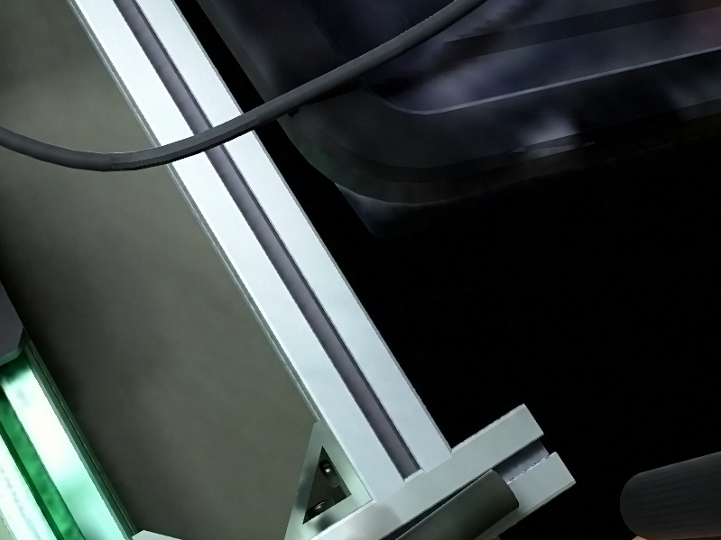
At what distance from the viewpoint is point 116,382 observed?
1.571ft

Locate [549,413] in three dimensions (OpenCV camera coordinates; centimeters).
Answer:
(8.4, 6.3, 48.6)

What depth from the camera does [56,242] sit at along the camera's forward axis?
493mm

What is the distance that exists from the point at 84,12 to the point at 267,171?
4.23 inches

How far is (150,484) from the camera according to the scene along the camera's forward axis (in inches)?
18.45

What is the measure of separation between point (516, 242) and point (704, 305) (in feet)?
0.297

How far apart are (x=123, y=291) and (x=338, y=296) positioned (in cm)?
10.3

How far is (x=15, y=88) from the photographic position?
0.511 m

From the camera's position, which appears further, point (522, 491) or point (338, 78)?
point (522, 491)

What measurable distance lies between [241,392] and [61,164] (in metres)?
0.197

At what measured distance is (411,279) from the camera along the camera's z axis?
0.498m

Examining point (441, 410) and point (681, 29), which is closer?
point (681, 29)

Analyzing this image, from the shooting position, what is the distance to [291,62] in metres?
0.296

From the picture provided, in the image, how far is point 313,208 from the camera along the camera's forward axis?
50.4cm

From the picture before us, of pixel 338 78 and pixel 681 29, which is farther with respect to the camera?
pixel 681 29

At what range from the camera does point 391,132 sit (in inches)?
11.49

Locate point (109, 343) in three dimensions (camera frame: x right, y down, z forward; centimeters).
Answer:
(-11.0, 3.2, 48.3)
